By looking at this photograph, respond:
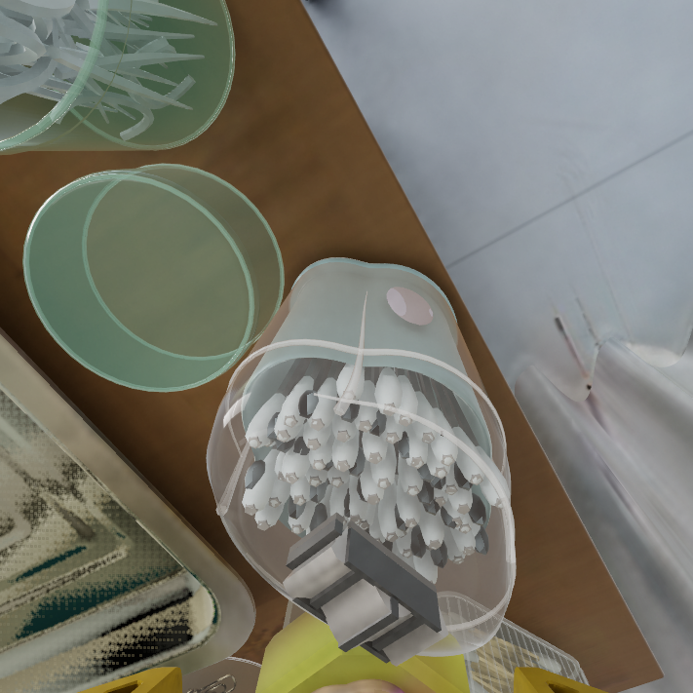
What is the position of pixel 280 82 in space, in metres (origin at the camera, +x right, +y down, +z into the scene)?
(-0.017, -0.074, 0.117)

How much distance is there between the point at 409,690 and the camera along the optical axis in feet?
0.32

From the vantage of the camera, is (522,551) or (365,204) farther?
(522,551)

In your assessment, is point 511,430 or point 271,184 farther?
point 511,430

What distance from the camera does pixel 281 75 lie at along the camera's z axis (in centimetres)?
11.6

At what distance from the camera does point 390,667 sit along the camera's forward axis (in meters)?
0.10

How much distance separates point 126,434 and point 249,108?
125 millimetres

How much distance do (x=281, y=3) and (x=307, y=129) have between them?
0.03 m

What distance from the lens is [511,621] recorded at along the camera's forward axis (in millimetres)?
197

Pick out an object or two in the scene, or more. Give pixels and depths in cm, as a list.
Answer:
- green round container (175, 251): 10.9 cm
- clear-topped oval container (315, 414): 5.9 cm

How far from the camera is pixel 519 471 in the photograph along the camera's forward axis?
162 millimetres

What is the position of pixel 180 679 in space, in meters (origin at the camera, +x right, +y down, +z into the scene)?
(-0.038, 0.079, 0.106)

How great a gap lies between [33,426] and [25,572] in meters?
0.08

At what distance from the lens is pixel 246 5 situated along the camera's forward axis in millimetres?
111

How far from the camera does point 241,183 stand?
12.9cm

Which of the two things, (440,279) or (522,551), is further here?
(522,551)

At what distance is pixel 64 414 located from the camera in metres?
0.14

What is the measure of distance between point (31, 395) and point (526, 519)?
182 millimetres
